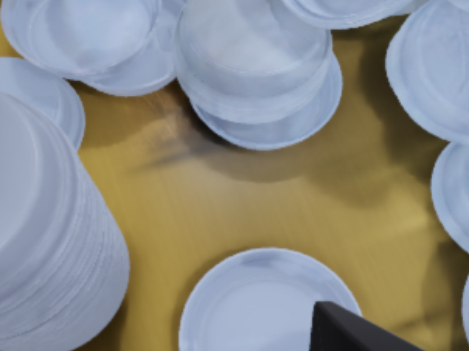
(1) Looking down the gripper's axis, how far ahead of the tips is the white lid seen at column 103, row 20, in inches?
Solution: 9.4 in
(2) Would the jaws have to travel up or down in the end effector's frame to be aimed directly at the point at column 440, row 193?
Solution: Down
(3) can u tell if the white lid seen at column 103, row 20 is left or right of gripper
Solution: Left
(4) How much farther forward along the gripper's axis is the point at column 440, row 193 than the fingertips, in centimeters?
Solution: 17.7 cm
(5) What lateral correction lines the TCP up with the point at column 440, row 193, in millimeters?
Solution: Right: 129 mm
